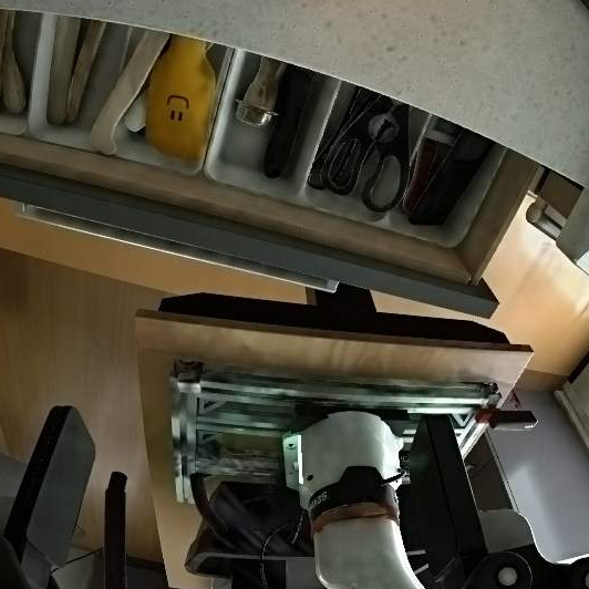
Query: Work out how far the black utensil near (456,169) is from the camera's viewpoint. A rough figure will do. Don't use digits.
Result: forty-one centimetres
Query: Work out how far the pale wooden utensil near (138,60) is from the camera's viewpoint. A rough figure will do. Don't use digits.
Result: thirty-two centimetres
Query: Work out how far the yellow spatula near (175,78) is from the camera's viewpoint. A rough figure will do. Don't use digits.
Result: thirty-three centimetres
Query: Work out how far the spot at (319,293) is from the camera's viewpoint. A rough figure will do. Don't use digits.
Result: seventy centimetres
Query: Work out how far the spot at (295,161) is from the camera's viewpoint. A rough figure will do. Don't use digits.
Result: forty-three centimetres
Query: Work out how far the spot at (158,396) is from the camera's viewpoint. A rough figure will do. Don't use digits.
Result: sixty-five centimetres
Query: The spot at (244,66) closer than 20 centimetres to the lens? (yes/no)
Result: no
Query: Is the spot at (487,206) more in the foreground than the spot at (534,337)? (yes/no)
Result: yes
